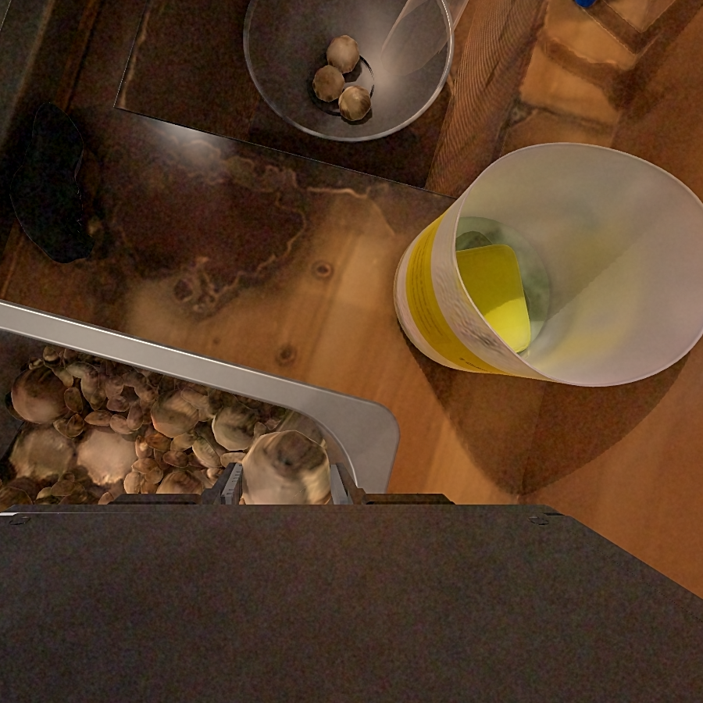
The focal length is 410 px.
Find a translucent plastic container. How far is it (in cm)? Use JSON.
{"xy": [628, 306], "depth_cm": 29.1}
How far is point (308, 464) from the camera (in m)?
0.184
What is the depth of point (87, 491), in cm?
33.7
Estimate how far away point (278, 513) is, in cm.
10.3
